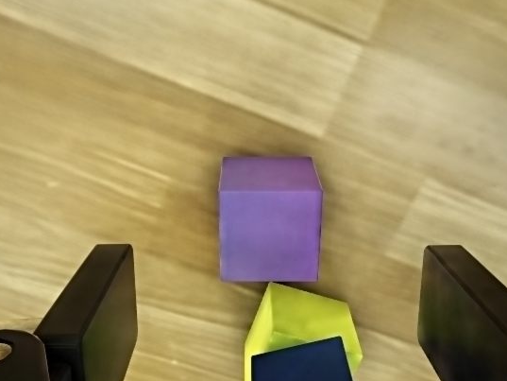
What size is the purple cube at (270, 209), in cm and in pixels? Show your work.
Actual size ≈ 3.4 cm
Edges: (270, 156), (270, 281)
Size in the image = 281 - 156 = 125 px
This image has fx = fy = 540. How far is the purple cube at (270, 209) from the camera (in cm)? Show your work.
Depth = focal length × actual size / size in the image = 540 × 3.4 / 125 = 14.7 cm
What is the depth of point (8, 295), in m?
0.171
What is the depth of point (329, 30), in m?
0.139
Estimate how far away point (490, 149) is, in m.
0.152
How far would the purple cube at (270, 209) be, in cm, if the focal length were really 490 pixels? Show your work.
Depth = focal length × actual size / size in the image = 490 × 3.4 / 125 = 13.3 cm
